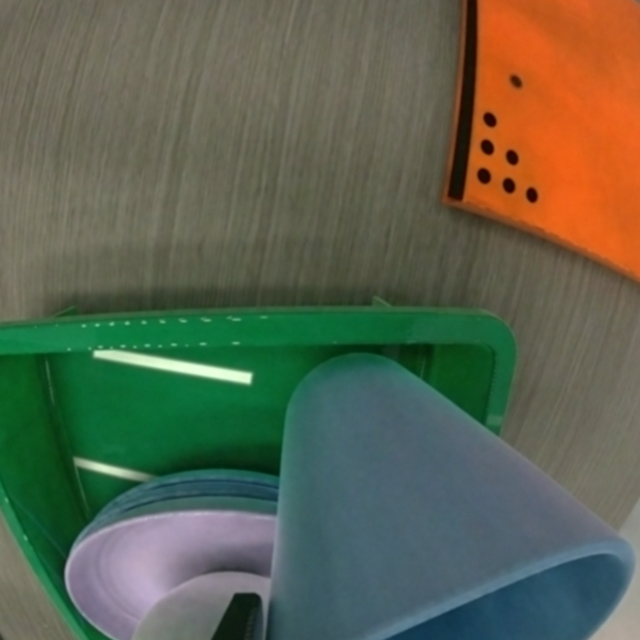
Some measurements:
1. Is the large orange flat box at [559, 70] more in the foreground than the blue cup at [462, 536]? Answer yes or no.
No
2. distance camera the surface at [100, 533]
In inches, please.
5.3 inches
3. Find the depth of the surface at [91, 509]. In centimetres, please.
19.9 centimetres
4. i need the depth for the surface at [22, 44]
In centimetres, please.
13.2 centimetres
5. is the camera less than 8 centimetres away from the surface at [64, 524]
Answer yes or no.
No
